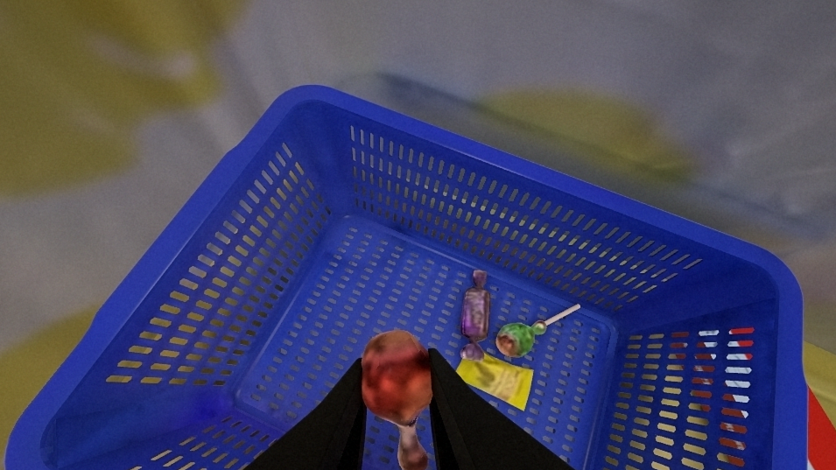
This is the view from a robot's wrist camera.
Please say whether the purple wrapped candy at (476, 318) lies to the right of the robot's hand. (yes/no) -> yes
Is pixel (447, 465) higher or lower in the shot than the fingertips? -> lower
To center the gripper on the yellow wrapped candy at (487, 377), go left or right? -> right
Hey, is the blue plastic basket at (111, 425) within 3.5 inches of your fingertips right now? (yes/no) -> no
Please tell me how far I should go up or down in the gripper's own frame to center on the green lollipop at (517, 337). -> down by 3 inches
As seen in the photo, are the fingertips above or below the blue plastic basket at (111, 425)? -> above
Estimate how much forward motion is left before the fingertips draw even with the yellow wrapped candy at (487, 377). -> 4 inches
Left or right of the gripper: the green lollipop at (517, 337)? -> right
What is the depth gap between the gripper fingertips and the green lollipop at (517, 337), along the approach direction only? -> 4 inches
